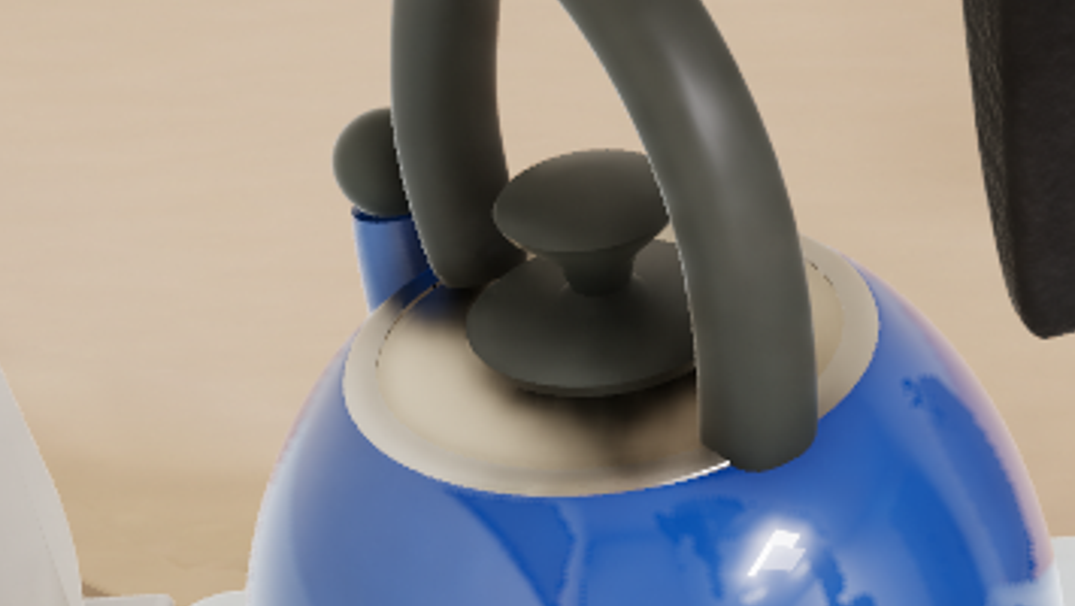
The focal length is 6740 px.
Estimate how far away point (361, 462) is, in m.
1.24
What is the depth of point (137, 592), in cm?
149.8
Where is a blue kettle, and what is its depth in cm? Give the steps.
Pixel: (658, 431)
Edges: (296, 412), (998, 409)
Size in pixels = sqrt((998 - 296)^2 + (412 - 409)^2) = 702 px
Real size: about 13.2 cm
Depth = focal length * real size / size in pixels = 6740 * 13.2 / 702 = 126.7 cm
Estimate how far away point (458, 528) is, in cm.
122.5
